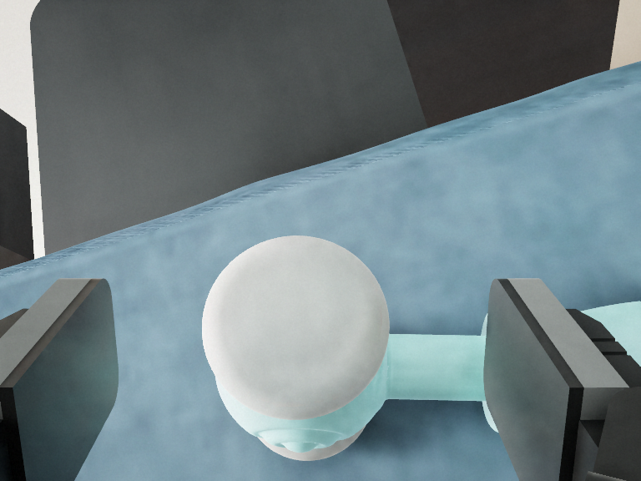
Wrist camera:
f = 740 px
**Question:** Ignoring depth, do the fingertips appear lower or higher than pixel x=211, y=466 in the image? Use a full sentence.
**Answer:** The fingertips are higher in the image.

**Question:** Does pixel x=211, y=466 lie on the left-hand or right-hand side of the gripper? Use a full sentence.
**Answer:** The side of the gripper that pixel x=211, y=466 is on is the left.

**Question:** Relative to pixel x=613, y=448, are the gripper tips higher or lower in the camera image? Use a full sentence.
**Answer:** In the camera image, the gripper tips appear higher than pixel x=613, y=448.

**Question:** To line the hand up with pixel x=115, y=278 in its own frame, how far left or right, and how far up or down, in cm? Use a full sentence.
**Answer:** To line the gripper up with pixel x=115, y=278 in its own frame, it should move 6.0 cm to the left and 3.1 cm down.

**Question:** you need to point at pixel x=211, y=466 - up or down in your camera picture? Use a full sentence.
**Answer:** In the camera picture, the jaws need to travel toward pixel x=211, y=466 by going down.

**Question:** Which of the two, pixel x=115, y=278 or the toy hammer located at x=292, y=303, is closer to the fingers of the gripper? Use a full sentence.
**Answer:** Between pixel x=115, y=278 and the toy hammer located at x=292, y=303, the closer to the fingers is the toy hammer located at x=292, y=303.

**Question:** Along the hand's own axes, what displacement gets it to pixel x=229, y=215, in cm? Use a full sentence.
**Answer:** Using the gripper's own axes, the move from the fingertips to pixel x=229, y=215 is 2.4 cm to the left, 1.1 cm down and 11.0 cm forward.

